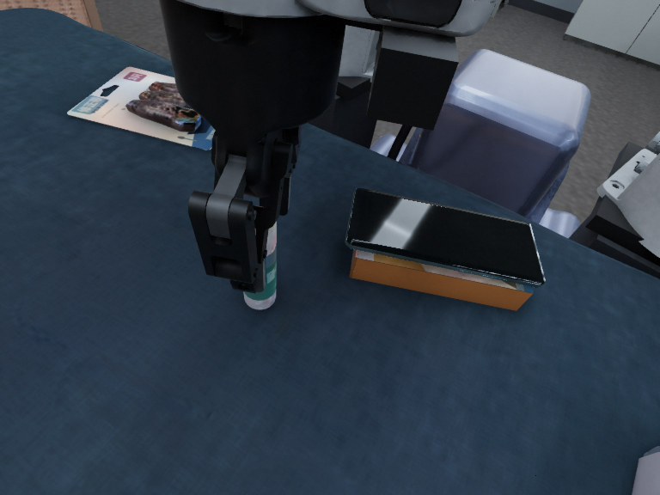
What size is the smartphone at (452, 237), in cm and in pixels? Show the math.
Actual span ≈ 16.6 cm
Endpoints: (349, 216), (538, 256)
Span in the image = √((538 - 349)² + (256 - 216)²) = 193 px
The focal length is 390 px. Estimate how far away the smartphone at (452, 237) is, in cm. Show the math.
Distance = focal length · actual span / span in the image = 390 · 16.6 / 193 = 33.5 cm
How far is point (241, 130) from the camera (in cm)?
16.2
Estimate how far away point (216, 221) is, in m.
0.16
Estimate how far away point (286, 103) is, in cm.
15.7
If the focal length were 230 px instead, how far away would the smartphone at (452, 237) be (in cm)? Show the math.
Distance = focal length · actual span / span in the image = 230 · 16.6 / 193 = 19.8 cm
